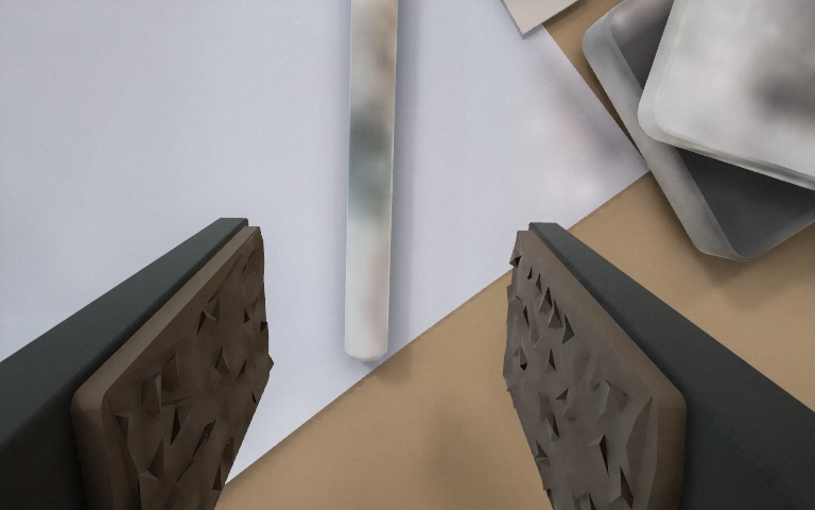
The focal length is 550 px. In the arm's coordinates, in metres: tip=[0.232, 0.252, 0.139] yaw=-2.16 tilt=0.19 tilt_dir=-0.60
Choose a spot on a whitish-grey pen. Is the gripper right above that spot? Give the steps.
Whitish-grey pen: pixel (367, 141)
Going straight down, the gripper lands at: (389, 263)
Offset right in the picture ≈ -0.005 m
Offset up in the picture ≈ 0.027 m
Picture right, in the arm's axes = (cos(yaw), sin(yaw)) = (cos(-2.16), sin(-2.16)) = (-0.556, -0.831)
Picture up, in the arm's axes = (-sin(yaw), cos(yaw)) = (0.831, -0.556)
Move = offset right × picture right + offset up × picture up = -0.005 × (-0.556, -0.831) + 0.027 × (0.831, -0.556) = (0.025, -0.011) m
New position = tip + move = (0.232, 0.252) + (0.025, -0.011) = (0.257, 0.241) m
Length of the move = √(0.025² + (-0.011)²) = 0.027 m
Lined up (within 0.02 m)? 0.027 ≥ 0.02, so no
